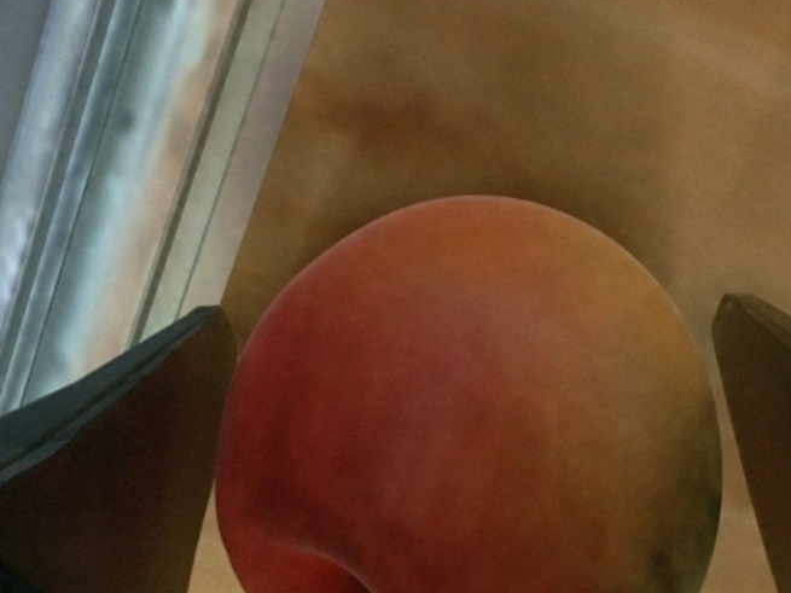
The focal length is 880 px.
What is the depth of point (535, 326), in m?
0.107
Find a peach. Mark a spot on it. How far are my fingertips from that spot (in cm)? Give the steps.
Where the fingertips would meet: pixel (472, 290), depth ≈ 14.3 cm
Peach: pixel (358, 481), depth ≈ 10.4 cm
Ahead = object depth − fingertip depth = 10.4 − 14.3 = -3.9 cm
Right of the fingertips ≈ -1.4 cm
Down from the fingertips ≈ 1.9 cm
Total distance = √(ahead² + right² + down²) = √((-3.9)² + (-1.4)² + 1.9²) = 4.6 cm
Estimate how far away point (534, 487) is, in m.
0.102
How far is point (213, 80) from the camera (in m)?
0.204
